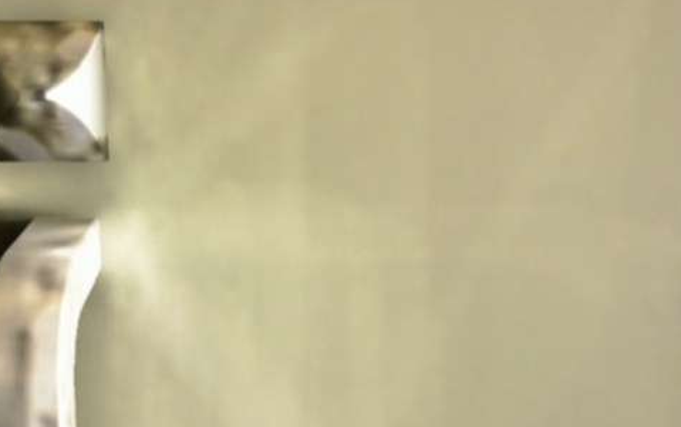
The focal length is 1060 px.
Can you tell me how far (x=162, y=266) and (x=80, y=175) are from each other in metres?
0.015

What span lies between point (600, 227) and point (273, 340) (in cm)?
4.5

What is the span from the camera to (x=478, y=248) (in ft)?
0.454

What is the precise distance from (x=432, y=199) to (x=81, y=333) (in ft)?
0.159

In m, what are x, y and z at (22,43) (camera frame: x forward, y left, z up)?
(0.128, 0.038, 0.020)

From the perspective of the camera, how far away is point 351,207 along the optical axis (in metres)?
0.136

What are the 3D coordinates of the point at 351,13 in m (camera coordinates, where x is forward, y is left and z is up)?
(0.133, -0.001, 0.024)

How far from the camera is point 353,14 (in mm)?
133

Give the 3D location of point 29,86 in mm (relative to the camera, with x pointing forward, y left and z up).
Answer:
(124, 36, 15)

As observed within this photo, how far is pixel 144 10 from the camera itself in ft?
0.429

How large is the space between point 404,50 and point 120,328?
50mm

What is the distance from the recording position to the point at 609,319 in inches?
5.56

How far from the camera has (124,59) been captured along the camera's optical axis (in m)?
0.131

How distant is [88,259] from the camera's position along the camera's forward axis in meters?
0.126

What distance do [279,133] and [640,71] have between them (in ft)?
0.149

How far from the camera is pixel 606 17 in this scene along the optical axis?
0.443 ft

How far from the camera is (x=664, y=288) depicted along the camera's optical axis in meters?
0.141

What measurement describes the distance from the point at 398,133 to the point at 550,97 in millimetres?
19
